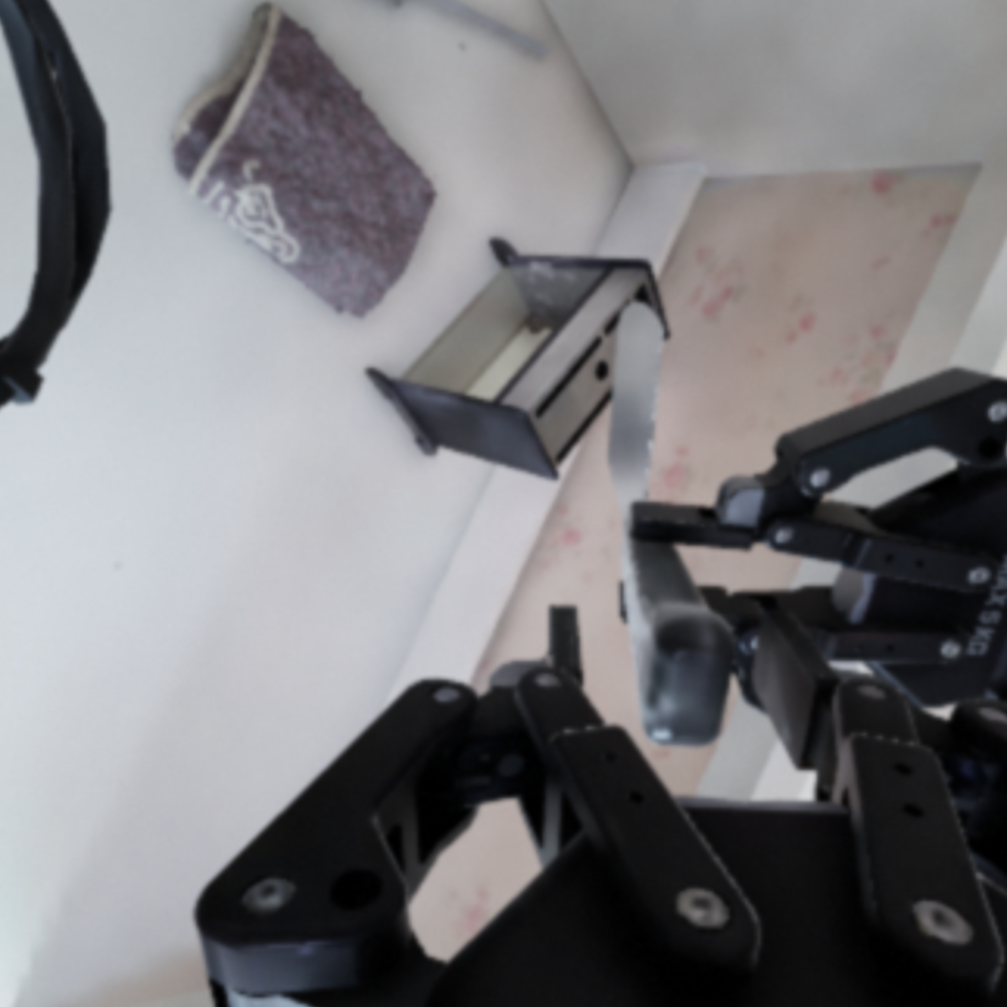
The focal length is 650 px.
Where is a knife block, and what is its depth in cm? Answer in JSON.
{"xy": [525, 366], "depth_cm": 59.5}
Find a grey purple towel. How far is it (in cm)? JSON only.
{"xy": [300, 141], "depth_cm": 51.1}
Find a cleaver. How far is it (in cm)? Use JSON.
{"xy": [684, 715], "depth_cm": 14.4}
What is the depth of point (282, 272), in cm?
57.4
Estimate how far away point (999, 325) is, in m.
0.353
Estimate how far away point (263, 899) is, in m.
0.075
